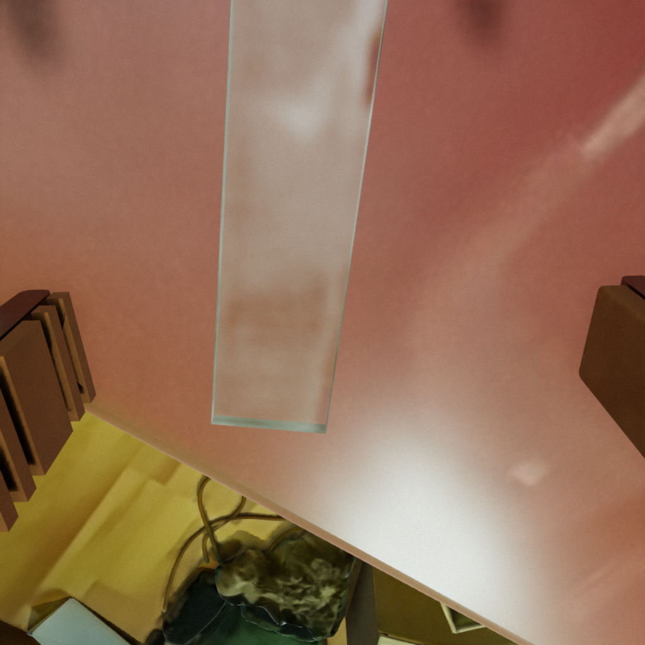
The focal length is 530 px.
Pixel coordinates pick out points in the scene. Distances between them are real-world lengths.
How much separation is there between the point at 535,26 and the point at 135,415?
114mm

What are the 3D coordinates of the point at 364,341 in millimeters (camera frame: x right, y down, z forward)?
(9, 4, 117)

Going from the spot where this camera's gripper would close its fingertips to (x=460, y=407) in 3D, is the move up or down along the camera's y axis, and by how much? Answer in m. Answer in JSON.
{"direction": "down", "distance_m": 0.018}

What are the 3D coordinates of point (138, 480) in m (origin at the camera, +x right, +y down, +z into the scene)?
(-0.268, 0.231, 0.771)

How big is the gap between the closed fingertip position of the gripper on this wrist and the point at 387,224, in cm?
4.3

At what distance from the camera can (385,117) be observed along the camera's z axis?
10.0cm

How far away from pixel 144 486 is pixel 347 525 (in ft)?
2.353

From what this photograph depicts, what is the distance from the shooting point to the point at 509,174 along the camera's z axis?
104mm

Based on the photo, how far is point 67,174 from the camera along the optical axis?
10.2 cm

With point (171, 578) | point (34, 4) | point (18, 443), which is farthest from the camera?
point (171, 578)

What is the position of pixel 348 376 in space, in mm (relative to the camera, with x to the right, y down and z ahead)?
(6, 12, 120)

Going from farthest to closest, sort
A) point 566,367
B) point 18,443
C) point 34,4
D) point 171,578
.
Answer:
1. point 171,578
2. point 566,367
3. point 34,4
4. point 18,443

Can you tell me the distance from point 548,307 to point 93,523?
2.782ft

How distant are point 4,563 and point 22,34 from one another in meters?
0.957

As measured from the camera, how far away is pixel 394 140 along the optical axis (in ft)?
0.332

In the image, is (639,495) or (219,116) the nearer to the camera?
(219,116)

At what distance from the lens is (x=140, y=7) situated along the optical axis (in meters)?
0.092

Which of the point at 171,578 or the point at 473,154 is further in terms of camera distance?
the point at 171,578

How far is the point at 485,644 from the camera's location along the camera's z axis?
0.651 meters

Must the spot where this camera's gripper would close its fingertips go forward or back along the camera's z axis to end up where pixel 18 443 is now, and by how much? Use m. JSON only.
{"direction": "back", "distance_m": 0.016}

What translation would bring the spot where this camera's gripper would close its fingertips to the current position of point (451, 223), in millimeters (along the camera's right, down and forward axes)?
(24, -22, 35)

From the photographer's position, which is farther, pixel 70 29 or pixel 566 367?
pixel 566 367

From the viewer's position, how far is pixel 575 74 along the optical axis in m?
0.097

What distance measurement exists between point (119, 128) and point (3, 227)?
3.2 cm

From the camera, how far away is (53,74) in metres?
0.096

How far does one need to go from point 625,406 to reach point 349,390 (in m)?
0.066

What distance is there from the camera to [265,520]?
31.64 inches
